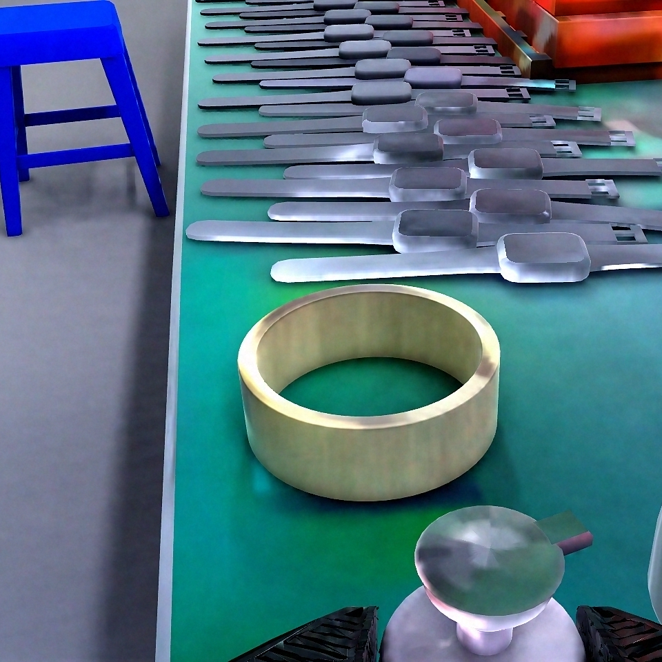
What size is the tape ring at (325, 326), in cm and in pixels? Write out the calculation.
Actual size ≈ 9.1 cm
Opposite edges: (241, 392), (498, 392)
Size in pixels = 498 - 241 = 257 px
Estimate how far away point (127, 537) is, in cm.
132.9
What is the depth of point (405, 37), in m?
0.793
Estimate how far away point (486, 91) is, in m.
0.682
